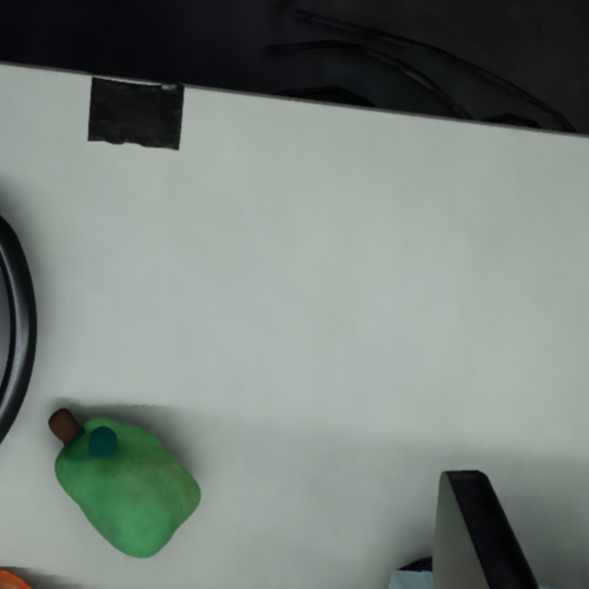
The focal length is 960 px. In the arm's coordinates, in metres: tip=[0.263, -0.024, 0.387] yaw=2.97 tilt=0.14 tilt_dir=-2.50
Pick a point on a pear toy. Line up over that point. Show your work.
Pear toy: at (153, 482)
Where the gripper would land: (146, 155)
Error right in the picture ≈ -0.001 m
Error up in the picture ≈ -0.170 m
Picture right, in the arm's axes = (cos(yaw), sin(yaw)) = (cos(2.97), sin(2.97)) = (-0.985, 0.171)
Picture up, in the arm's axes = (-sin(yaw), cos(yaw)) = (-0.171, -0.985)
Move = error right · picture right + error up · picture up = -0.001 · (-0.985, 0.171) + (-0.170) · (-0.171, -0.985) = (0.030, 0.167) m
Goal = tip + move = (0.263, -0.024) + (0.030, 0.167) = (0.293, 0.143) m
Distance to move = √(0.030² + 0.167²) = 0.170 m
Lined up already (within 0.02 m)? 0.170 ≥ 0.02, so no
